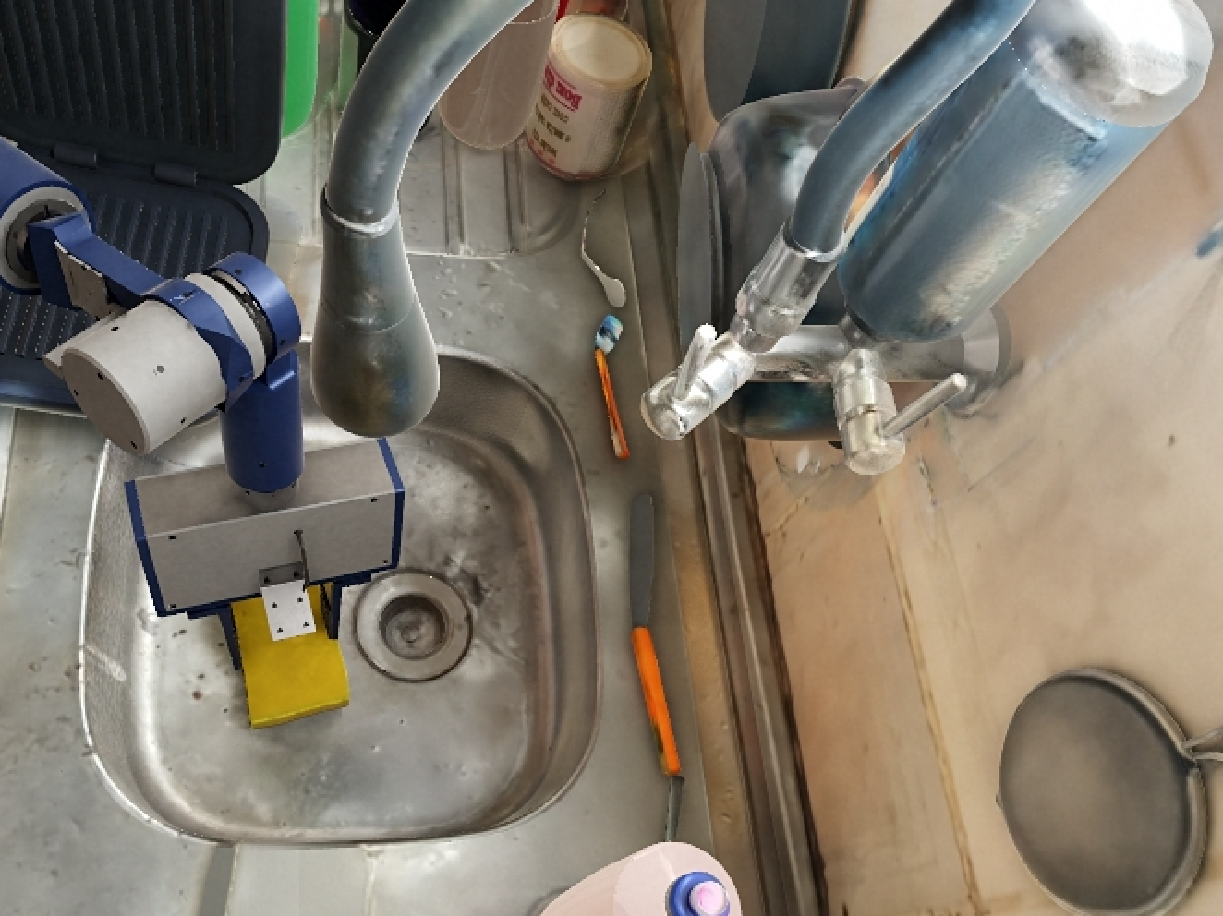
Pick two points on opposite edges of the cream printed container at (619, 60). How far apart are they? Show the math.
Actual span ~ 7.9 cm
Edges: (541, 82), (637, 109)
Apparent span = sqrt((637 - 541)**2 + (109 - 82)**2) = 100 px
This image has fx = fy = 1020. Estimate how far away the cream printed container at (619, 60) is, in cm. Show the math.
Depth = focal length * actual span / apparent span = 1020 * 7.9 / 100 = 80.6 cm
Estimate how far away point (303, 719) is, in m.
0.75
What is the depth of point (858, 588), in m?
0.58
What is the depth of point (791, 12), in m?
0.59
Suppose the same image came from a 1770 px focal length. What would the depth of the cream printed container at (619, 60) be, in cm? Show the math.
Depth = focal length * actual span / apparent span = 1770 * 7.9 / 100 = 139.8 cm
